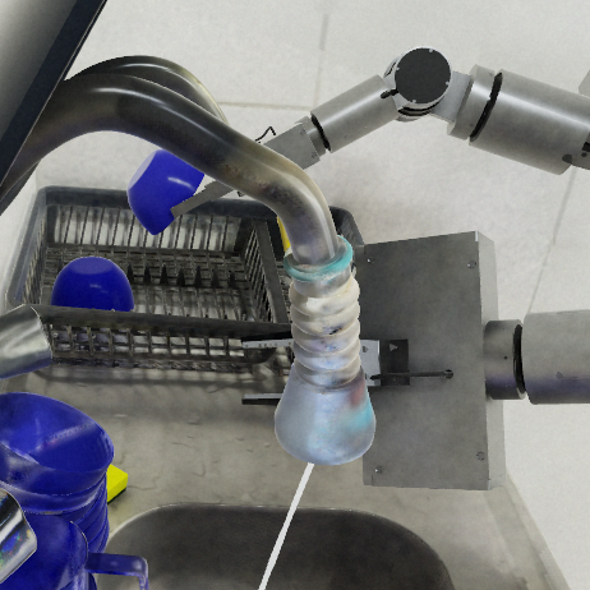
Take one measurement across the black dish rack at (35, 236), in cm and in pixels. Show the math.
Actual size ≈ 31.8 cm
Opposite edges: (14, 267), (280, 286)
Size in pixels = √((280 − 14)² + (286 − 267)²) = 267 px
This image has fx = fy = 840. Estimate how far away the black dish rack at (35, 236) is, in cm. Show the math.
Depth = focal length × actual size / size in pixels = 840 × 31.8 / 267 = 100.0 cm
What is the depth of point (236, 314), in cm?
105.1
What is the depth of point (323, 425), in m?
0.378
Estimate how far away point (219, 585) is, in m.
0.849
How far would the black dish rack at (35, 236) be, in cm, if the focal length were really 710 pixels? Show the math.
Depth = focal length × actual size / size in pixels = 710 × 31.8 / 267 = 84.6 cm
